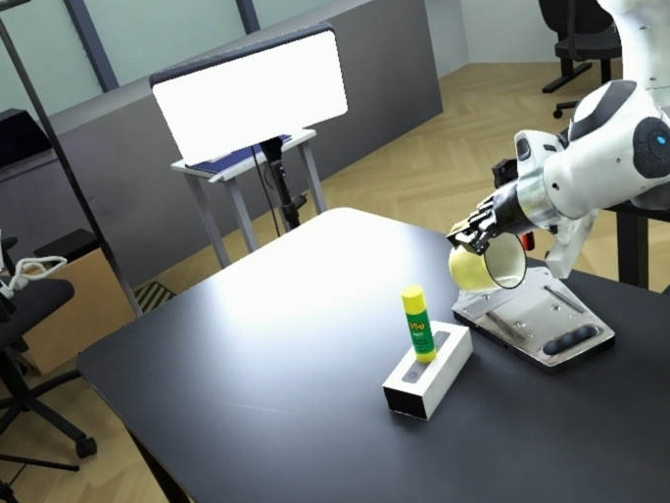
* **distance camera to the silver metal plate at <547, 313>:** 36.7 inches
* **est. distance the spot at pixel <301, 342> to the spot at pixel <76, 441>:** 53.6 inches
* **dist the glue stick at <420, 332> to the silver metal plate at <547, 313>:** 9.1 inches
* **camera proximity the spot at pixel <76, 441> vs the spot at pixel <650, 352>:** the spot at pixel <650, 352>
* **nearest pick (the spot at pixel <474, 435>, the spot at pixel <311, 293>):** the spot at pixel <474, 435>
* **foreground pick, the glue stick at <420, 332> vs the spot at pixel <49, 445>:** the glue stick at <420, 332>
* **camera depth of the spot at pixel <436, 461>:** 30.2 inches
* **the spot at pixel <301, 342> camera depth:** 42.1 inches
